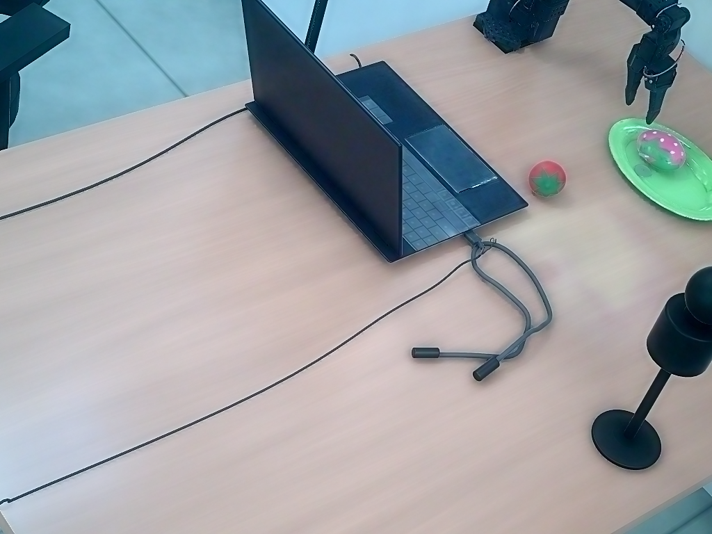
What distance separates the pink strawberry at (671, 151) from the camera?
2.21 m
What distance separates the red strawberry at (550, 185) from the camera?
2.10 m
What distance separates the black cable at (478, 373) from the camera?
1.85 m
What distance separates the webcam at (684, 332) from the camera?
1.66 m
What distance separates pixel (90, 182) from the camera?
1.95 m
